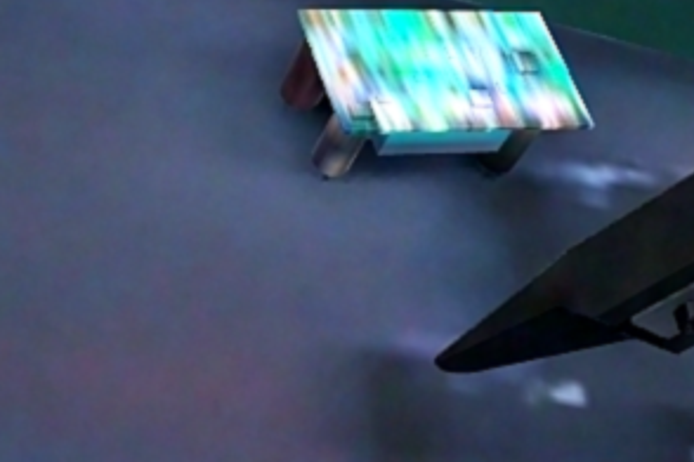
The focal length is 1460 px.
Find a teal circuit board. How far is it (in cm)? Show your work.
Pixel: (466, 64)
Edges: (280, 93), (577, 93)
Span in pixels = 577 - 280 = 297 px
True span ≈ 6.5 cm
Distance = focal length × true span / span in pixels = 1460 × 6.5 / 297 = 32.0 cm
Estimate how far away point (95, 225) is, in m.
0.299
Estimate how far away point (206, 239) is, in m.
0.304
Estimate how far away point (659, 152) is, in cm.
35.3
